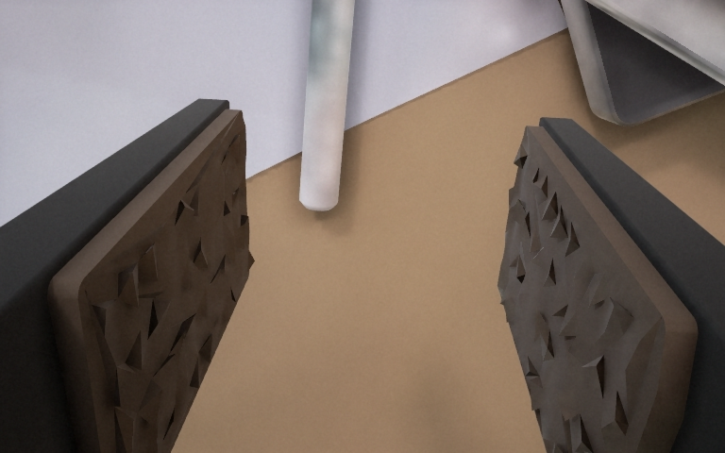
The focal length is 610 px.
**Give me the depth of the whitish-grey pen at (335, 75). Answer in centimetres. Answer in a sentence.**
That's 14.5 centimetres.

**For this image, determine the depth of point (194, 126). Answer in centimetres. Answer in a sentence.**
The camera is 6.7 centimetres from point (194, 126).

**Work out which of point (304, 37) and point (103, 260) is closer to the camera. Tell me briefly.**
Point (103, 260).

